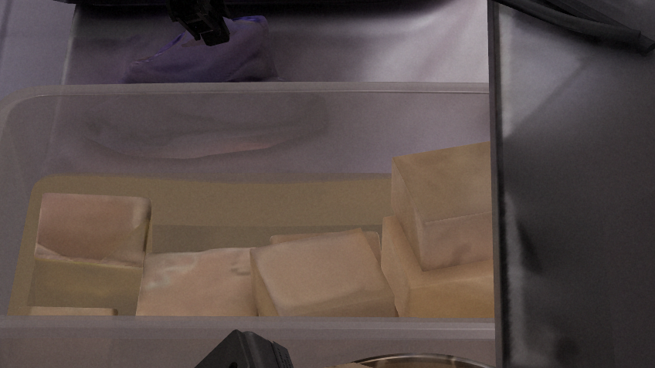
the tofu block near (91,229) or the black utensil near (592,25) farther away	The tofu block.
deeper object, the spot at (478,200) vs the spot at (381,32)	The spot at (381,32).
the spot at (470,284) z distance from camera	1.38 m.
